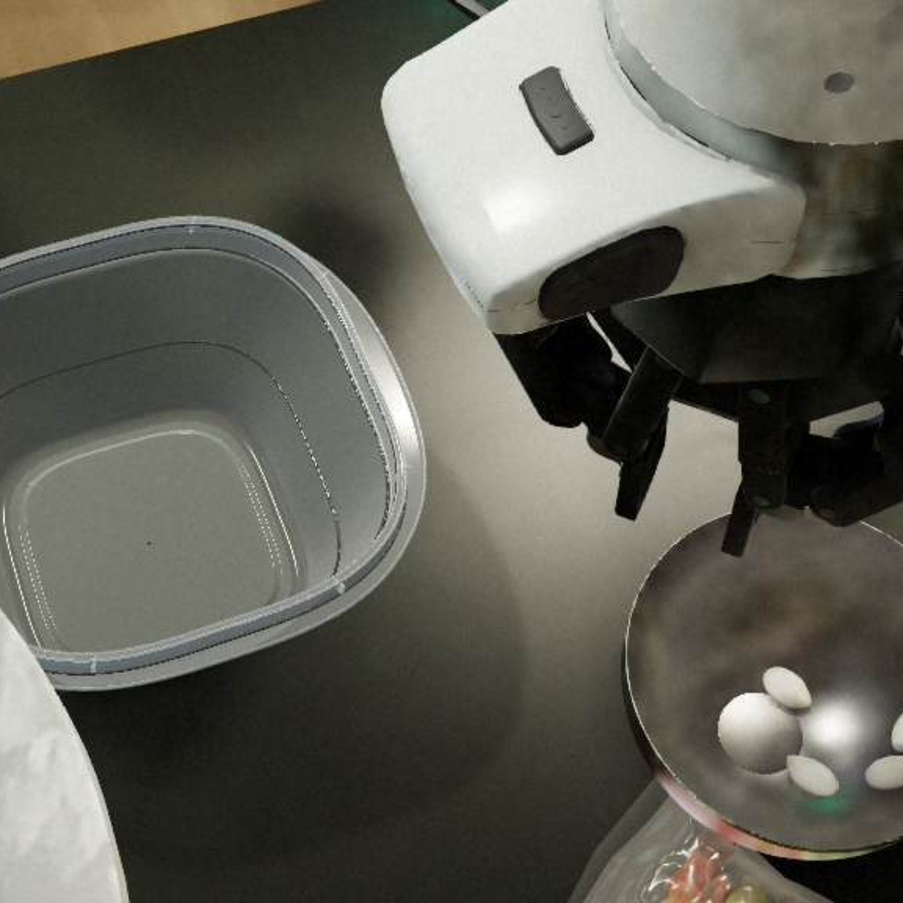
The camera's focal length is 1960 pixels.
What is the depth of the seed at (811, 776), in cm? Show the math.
Actual size ≈ 2.0 cm
Opposite edges: (787, 764), (838, 790)
Size in pixels = √((838 - 787)² + (790 - 764)²) = 57 px
Distance from the camera = focal length × actual size / size in pixels = 1960 × 2.0 / 57 = 68.8 cm
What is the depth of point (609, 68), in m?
0.404
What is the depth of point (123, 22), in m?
1.745
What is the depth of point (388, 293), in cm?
76.5
